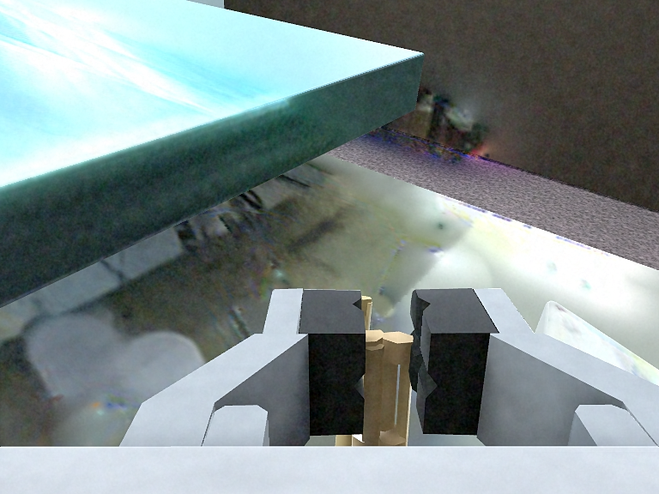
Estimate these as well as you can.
**Question:** How much farther from the camera is the point at <190, 4> than the point at <54, 121>?
**Answer:** ~0.474 m

**Question:** How much farther from the camera is the point at <48, 7> than the point at <112, 469>?
**Answer:** ~0.708 m

**Question:** How much farther from the camera is the point at <136, 32> than the point at <317, 125>?
**Answer:** ~0.116 m

**Question:** Please compute the straight-line distance between the point at <136, 32> and the point at <317, 125>.
**Answer:** ~0.297 m

**Question:** Can you estimate how far the point at <48, 7> is from the point at <241, 177>?
**Answer:** ~0.509 m

**Question:** Checking: how far is the point at <241, 177> from my camera right now?
**Answer:** ~0.471 m

